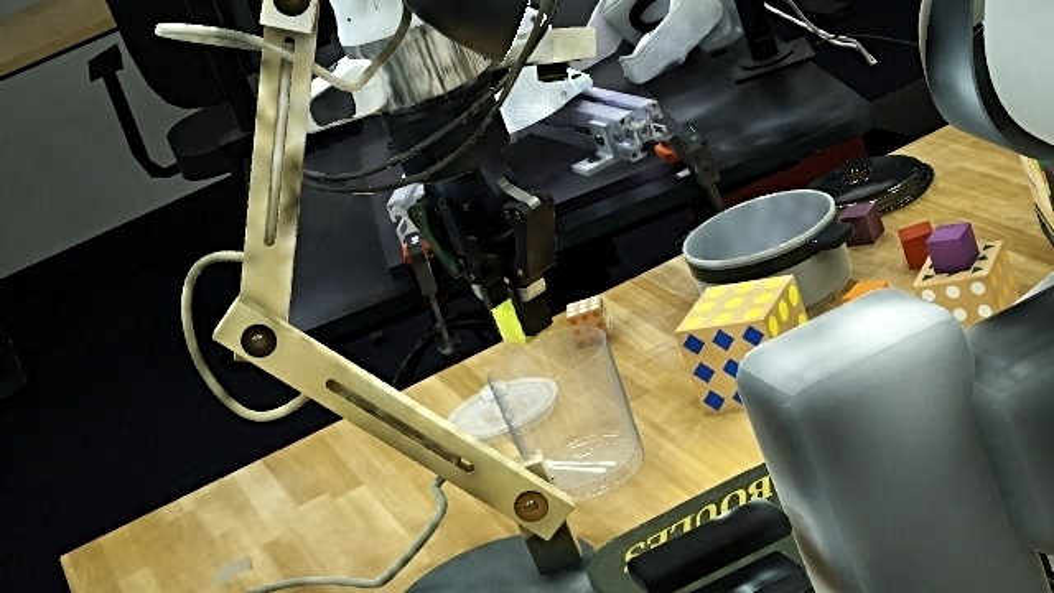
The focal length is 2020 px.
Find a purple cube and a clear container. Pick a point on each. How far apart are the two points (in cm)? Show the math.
Purple cube: pixel (957, 244), depth: about 136.9 cm
Clear container: pixel (580, 415), depth: about 136.0 cm
Offset in the image plane: about 28.1 cm
Depth offset = 136.9 - 136.0 = 0.9 cm
Distance = sqrt(offset in the image plane^2 + depth offset^2) = sqrt(28.1^2 + 0.9^2) = 28.1 cm
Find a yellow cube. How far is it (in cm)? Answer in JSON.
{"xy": [508, 313], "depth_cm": 137.1}
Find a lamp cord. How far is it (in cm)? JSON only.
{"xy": [414, 550], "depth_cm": 127.1}
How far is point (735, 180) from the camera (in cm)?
180.7
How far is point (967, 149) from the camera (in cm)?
174.8
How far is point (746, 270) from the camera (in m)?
1.529
